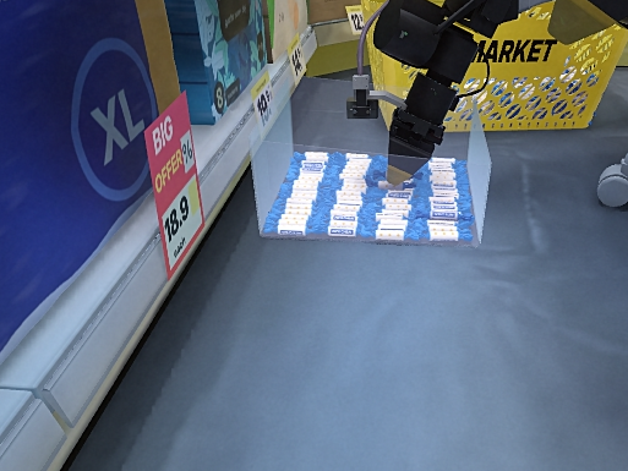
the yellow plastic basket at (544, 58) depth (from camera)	897 mm.
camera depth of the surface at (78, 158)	444 mm.
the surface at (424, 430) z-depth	443 mm.
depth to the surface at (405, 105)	705 mm.
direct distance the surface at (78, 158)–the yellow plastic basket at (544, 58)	755 mm.
